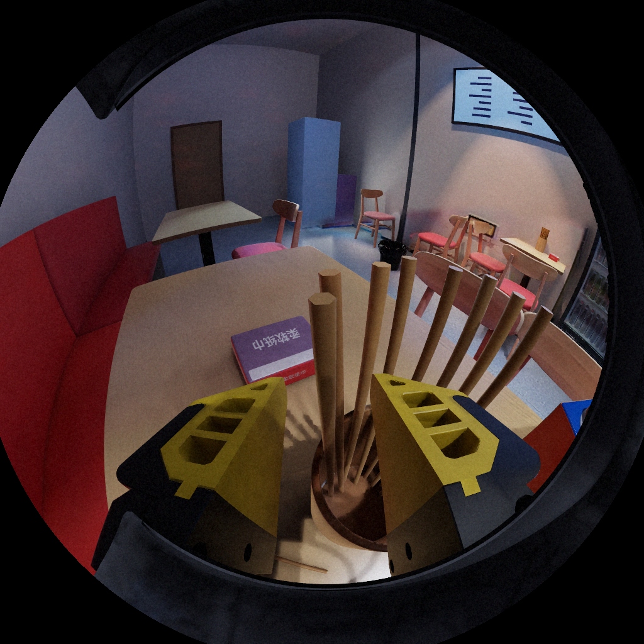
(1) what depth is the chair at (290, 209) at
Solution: Around 150.6 centimetres
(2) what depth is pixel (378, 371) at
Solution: Around 34.8 centimetres
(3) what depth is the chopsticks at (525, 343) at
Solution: Around 8.0 centimetres
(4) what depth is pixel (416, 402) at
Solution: Around 7.2 centimetres
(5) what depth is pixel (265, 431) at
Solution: Around 6.5 centimetres
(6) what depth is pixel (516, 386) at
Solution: Around 117.9 centimetres
